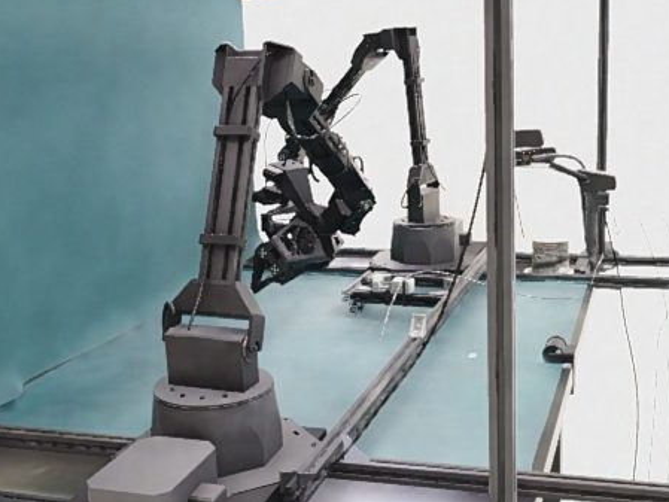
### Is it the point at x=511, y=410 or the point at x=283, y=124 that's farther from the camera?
the point at x=283, y=124

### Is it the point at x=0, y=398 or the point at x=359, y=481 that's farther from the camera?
the point at x=0, y=398

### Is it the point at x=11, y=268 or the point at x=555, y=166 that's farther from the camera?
the point at x=555, y=166

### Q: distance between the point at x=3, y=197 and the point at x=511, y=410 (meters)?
0.82 m

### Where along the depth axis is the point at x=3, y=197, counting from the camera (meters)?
1.31 m

